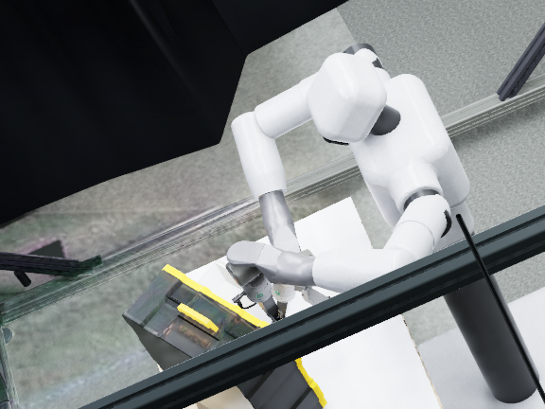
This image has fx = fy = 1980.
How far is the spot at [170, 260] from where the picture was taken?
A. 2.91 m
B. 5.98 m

B

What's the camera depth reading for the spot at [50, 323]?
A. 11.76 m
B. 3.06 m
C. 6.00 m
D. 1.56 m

C

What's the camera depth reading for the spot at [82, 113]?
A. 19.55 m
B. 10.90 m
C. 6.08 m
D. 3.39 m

C

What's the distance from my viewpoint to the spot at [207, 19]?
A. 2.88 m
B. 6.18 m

B

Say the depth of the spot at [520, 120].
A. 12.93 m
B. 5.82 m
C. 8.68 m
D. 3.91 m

B

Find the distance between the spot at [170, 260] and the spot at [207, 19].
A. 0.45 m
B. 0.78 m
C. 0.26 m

B

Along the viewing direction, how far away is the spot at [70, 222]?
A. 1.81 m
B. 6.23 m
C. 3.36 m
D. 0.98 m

B

